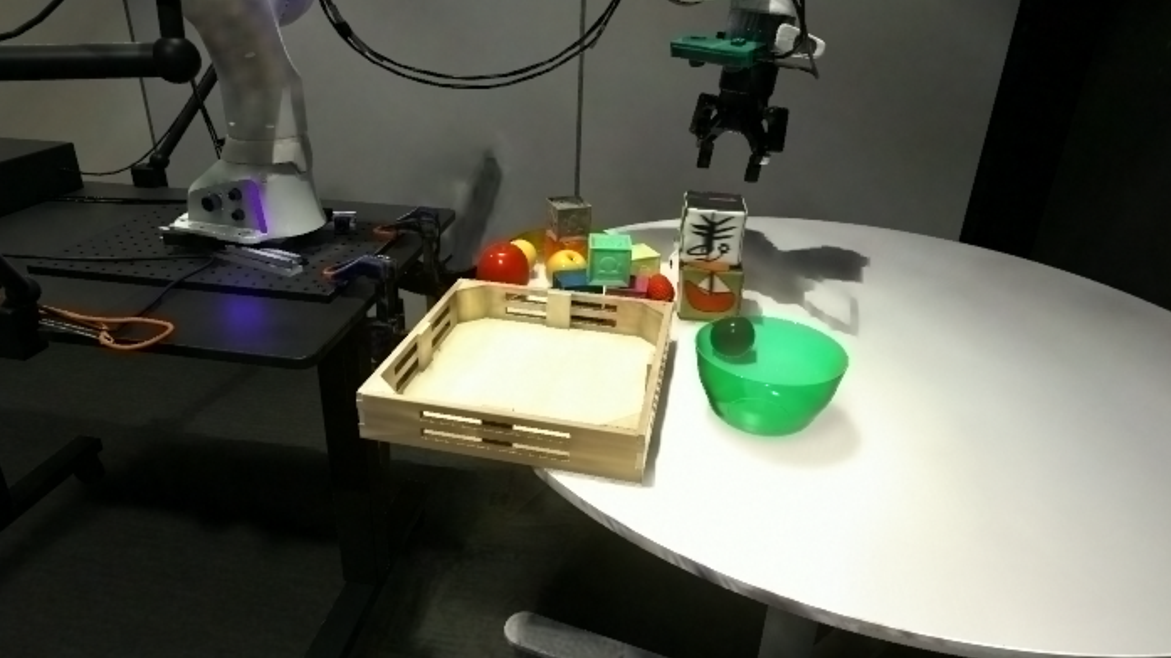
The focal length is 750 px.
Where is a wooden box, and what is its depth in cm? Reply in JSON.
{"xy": [577, 410], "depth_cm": 79.8}
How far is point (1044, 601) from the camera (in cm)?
57.5
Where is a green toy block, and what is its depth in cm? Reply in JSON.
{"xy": [614, 267], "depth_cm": 96.7}
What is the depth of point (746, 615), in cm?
150.0
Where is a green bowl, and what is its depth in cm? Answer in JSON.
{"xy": [755, 383], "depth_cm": 70.5}
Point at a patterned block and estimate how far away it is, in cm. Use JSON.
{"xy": [699, 296], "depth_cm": 99.0}
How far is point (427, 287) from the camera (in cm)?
122.6
